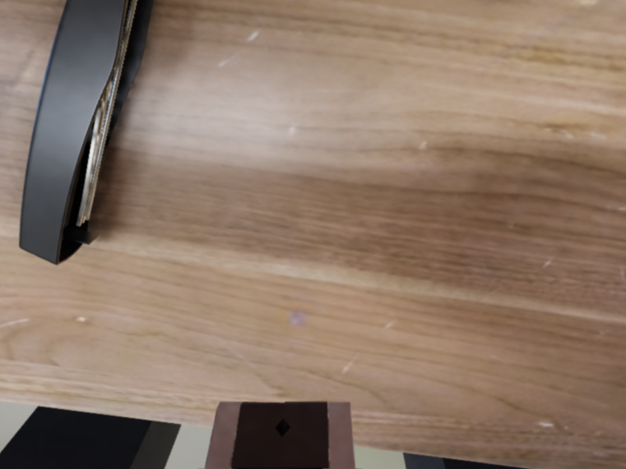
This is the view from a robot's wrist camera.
Prompt: Which one's nearer, pixel (x=37, y=436) or pixel (x=378, y=354)? Tell me briefly.
Response: It looks like pixel (x=378, y=354) is nearer.

Prompt: distance camera pixel (x=530, y=416)
Round it. Tell me briefly.
Response: Somewhere near 29cm.

Prompt: Say which is nearer to the lens: pixel (x=461, y=399) or pixel (x=65, y=206). Tell me briefly.
Response: Pixel (x=65, y=206) is in front.

Prompt: Tell me the distance between the camera and pixel (x=467, y=350). Round it. Tell me briefly.
Response: Depth: 28cm.

Prompt: Estimate the distance between the camera and pixel (x=382, y=216). Round it. Tell me briefly.
Response: Roughly 25cm.

Prompt: Estimate the true distance between pixel (x=65, y=206) and pixel (x=461, y=399). Round it. Tell me briefly.
Response: Around 23cm.

